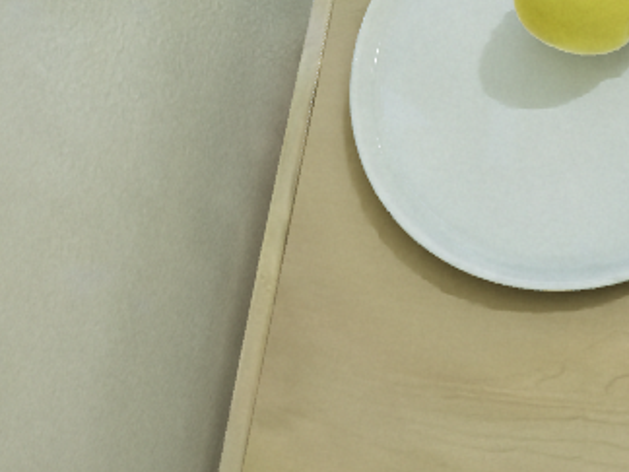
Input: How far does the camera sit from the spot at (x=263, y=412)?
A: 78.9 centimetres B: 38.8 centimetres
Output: B
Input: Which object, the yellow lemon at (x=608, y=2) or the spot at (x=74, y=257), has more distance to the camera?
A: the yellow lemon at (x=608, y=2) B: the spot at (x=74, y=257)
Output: B
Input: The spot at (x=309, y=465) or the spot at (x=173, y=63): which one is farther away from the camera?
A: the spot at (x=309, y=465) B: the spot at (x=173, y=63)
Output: B
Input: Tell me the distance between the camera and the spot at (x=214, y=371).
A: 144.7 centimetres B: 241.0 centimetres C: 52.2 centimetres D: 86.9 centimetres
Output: C
